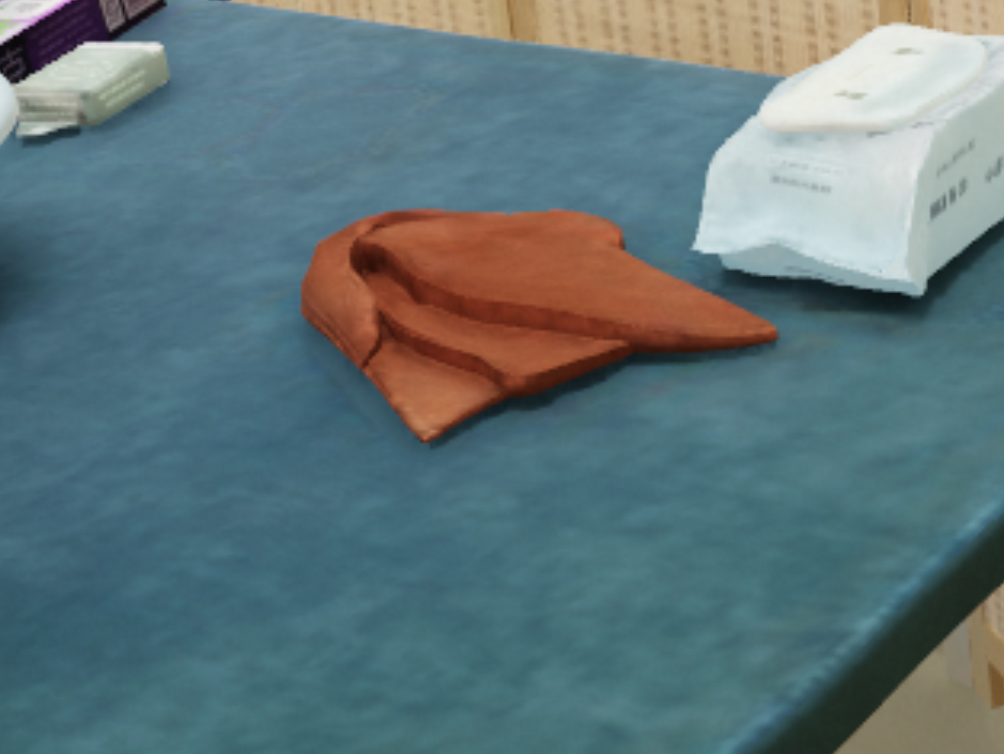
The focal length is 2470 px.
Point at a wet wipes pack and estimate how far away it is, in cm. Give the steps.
Pixel: (842, 200)
Opposite edges: (802, 72), (959, 252)
Size in pixels = √((959 - 802)² + (252 - 72)²) = 239 px
Physical size ≈ 10.7 cm
Distance from the camera = focal length · physical size / size in pixels = 2470 · 10.7 / 239 = 110.6 cm
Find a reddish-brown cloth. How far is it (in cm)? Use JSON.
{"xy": [469, 319], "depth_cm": 101.6}
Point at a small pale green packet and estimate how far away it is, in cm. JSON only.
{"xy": [113, 65], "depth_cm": 138.3}
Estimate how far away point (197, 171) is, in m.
1.272
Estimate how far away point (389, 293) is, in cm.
105.1
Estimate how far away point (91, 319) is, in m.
1.109
